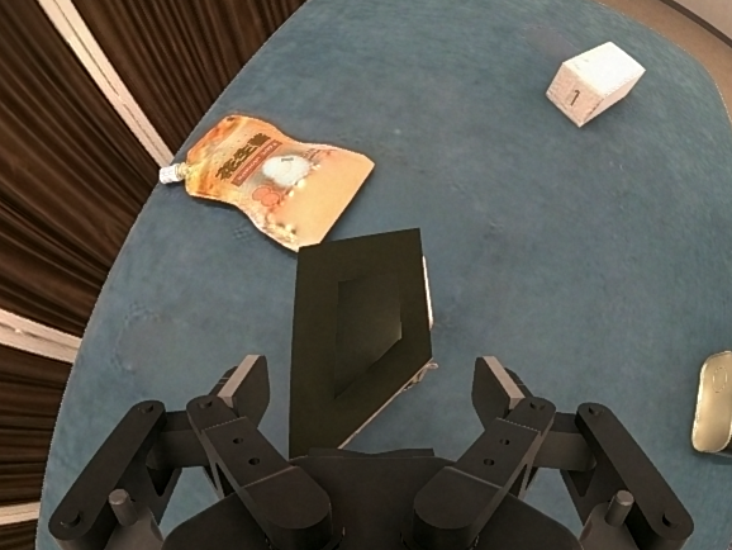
From the camera, how far is the black open box @ [359, 347]?
=> 17.1 cm
How far is the orange spout pouch @ [315, 189] from me, looking through this camera?
=> 29.4 cm
camera distance: the point at [24, 283] less than the white box @ [569, 91]?
=> no
how far away is the white box @ [569, 91] from the black open box @ [359, 347]
=> 36.5 cm
distance from the orange spout pouch @ [315, 189] to the point at [727, 488]?
=> 50.6 cm
